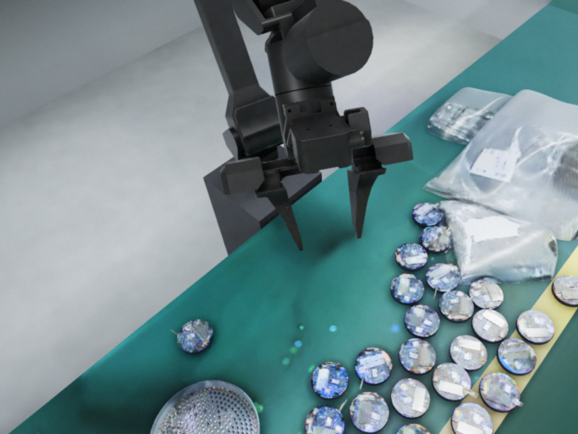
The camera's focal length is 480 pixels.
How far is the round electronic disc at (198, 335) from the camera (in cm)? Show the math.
Actual size ≈ 4.6 cm
Opposite edges: (177, 344), (213, 330)
Size in pixels = sqrt((213 - 177)^2 + (344 - 330)^2) = 39 px
Depth = focal length * actual size / size in pixels = 480 * 4.6 / 39 = 56.6 cm
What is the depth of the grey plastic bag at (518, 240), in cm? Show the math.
Actual size ≈ 14.4 cm
Opposite edges: (450, 242), (556, 240)
Size in pixels = sqrt((556 - 450)^2 + (242 - 240)^2) = 106 px
Depth = focal length * actual size / size in pixels = 480 * 14.4 / 106 = 65.2 cm
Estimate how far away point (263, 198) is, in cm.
76.6
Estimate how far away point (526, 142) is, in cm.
70.1
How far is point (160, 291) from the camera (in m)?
1.50
